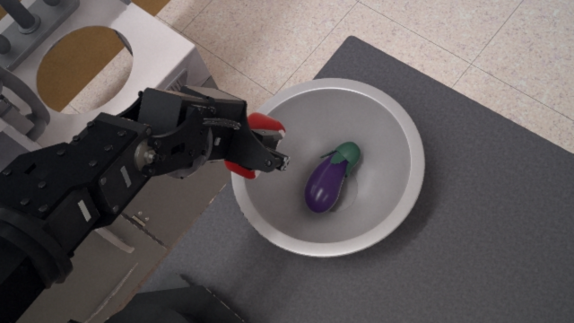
the surface at (270, 301) depth (from camera) (m):
0.555
depth reading for the purple toy eggplant at pixel (326, 180) (m):
0.558
the surface at (185, 222) range from camera (m):
1.143
camera-to-surface at (469, 2) distance (m):
1.343
camera range to the surface at (23, 231) (m):
0.274
